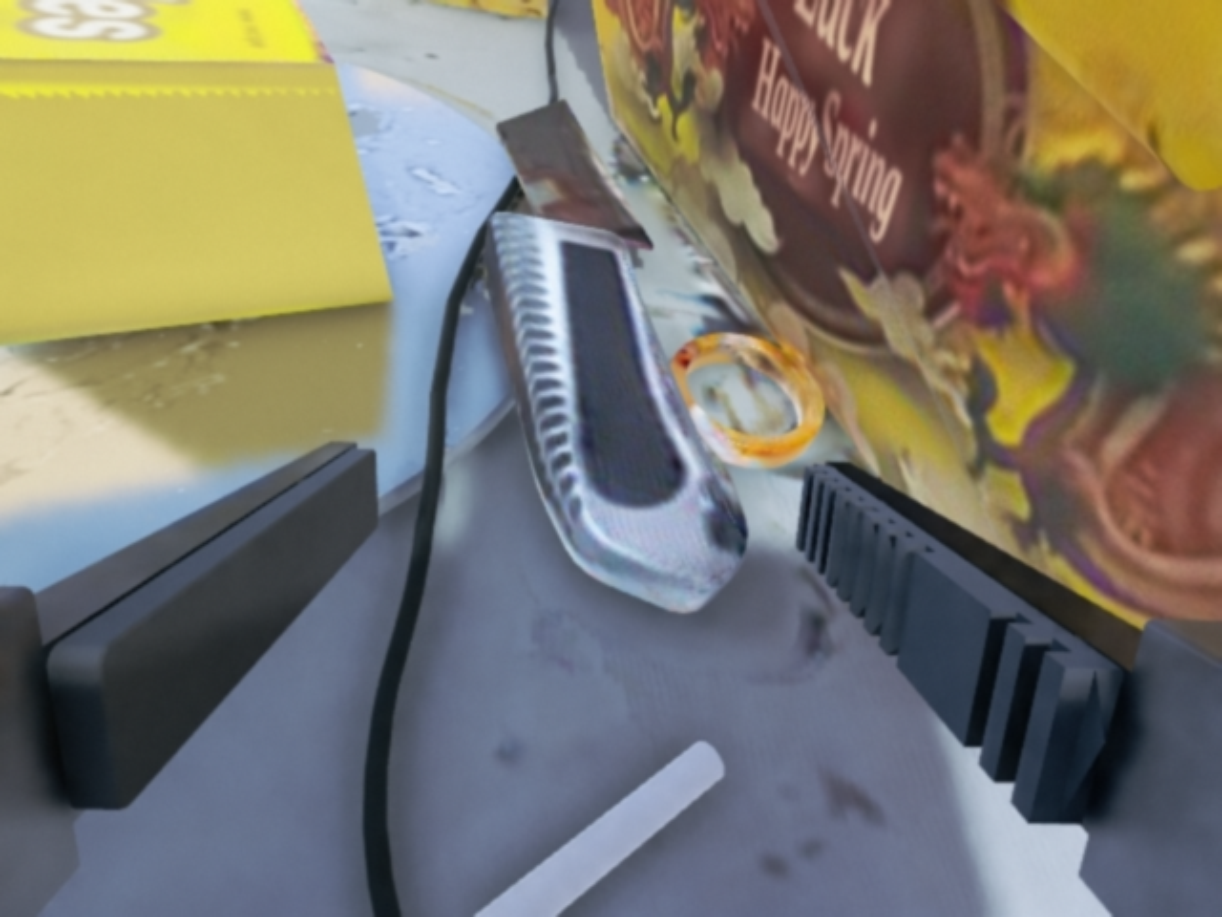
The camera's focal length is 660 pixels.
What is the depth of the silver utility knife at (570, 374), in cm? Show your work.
Physical size ≈ 4.0 cm
Endpoints: (513, 394), (660, 344)
Size in the image = √((660 - 513)² + (394 - 344)²) = 155 px
Distance from the camera = focal length × physical size / size in the image = 660 × 4.0 / 155 = 17.0 cm
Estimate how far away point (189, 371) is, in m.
0.16
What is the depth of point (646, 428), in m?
0.15
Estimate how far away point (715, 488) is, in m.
0.15
